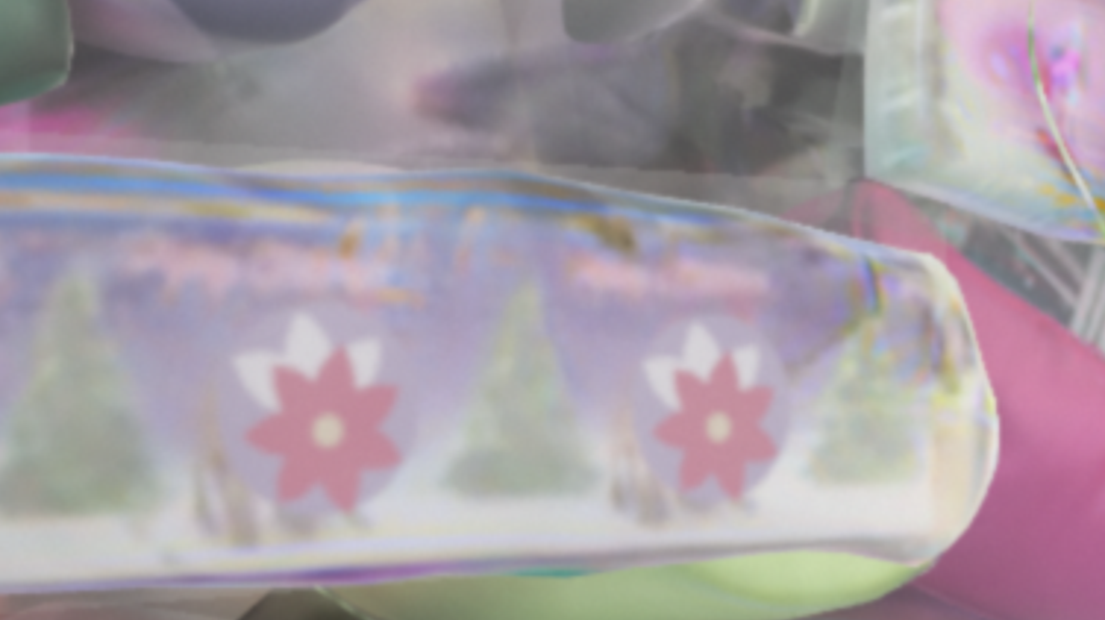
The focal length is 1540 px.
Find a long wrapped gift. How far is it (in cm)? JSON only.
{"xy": [113, 327], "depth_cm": 17.3}
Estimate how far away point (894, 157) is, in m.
0.292
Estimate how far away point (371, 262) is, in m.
0.187
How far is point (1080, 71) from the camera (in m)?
0.310
